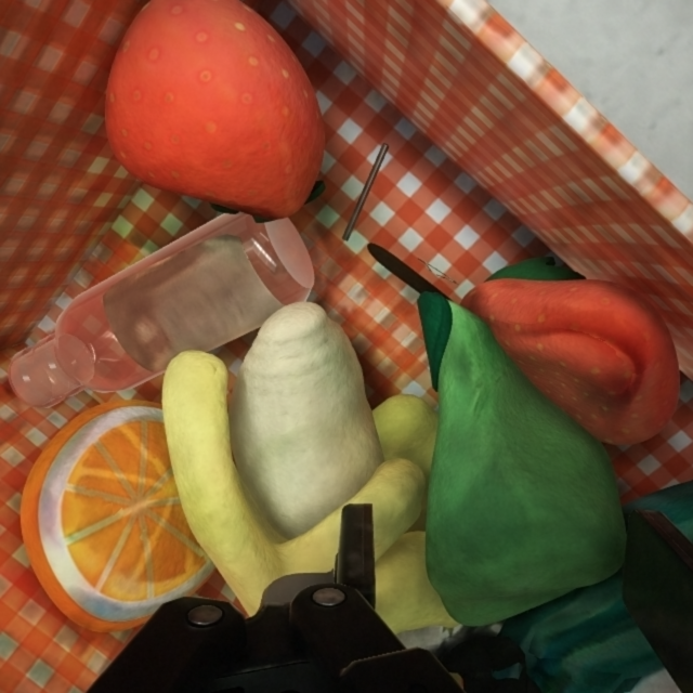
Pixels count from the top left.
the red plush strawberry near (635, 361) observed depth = 15.0 cm
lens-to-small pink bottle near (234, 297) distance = 18.9 cm
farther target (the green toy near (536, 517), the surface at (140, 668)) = The green toy near (536, 517)
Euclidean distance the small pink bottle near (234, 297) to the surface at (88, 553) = 7.2 cm
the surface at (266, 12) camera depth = 19.4 cm
